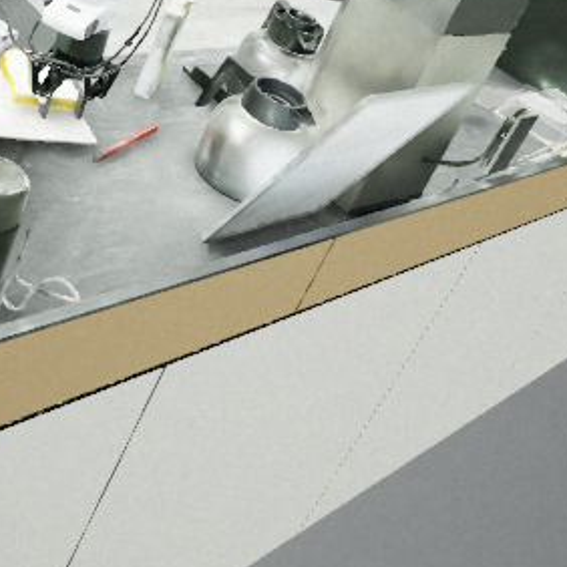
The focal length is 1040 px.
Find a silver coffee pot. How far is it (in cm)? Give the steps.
Position in the image: (246, 153)
Endpoints: (208, 184), (281, 80)
Apparent size = sqrt((281 - 208)^2 + (184 - 80)^2) = 127 px
Physical size: about 20.0 cm
Distance from the camera = focal length * physical size / apparent size = 1040 * 20.0 / 127 = 163.8 cm
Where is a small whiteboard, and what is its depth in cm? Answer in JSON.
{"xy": [348, 151], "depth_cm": 142.0}
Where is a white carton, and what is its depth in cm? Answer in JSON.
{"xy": [157, 59], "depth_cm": 173.2}
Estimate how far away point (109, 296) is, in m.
1.117
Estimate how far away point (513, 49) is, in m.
2.610
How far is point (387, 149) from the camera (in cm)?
152.7
